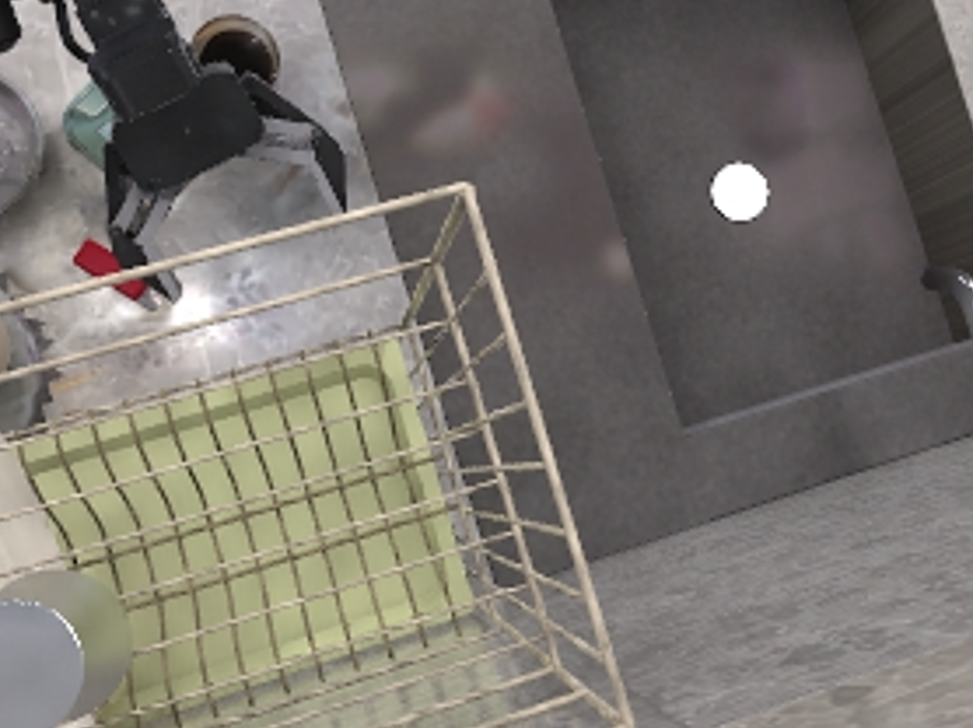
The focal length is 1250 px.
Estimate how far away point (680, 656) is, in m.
0.618
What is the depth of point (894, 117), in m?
1.317
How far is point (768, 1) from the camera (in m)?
1.333
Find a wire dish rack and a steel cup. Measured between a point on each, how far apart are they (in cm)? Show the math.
Wire dish rack: at (593, 701), depth ≈ 53.1 cm
Steel cup: at (33, 635), depth ≈ 51.1 cm
Gap in the image plane ≈ 23.2 cm
Depth gap = 53.1 - 51.1 = 2.0 cm
Total distance = sqrt(gap in the image plane^2 + depth gap^2) = sqrt(23.2^2 + 2.0^2) = 23.3 cm
